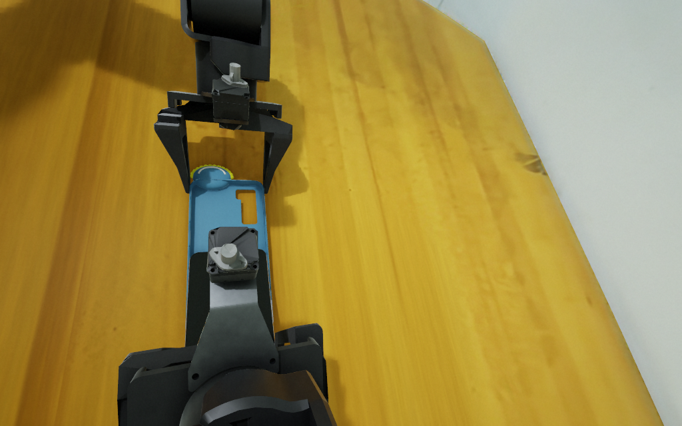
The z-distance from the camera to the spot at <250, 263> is 15.8 cm.
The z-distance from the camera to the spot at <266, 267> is 30.9 cm.
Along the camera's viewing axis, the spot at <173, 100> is 26.2 cm out.
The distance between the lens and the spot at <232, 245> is 14.6 cm.
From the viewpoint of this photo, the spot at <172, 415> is 15.4 cm away.
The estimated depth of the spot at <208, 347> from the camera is 15.9 cm.
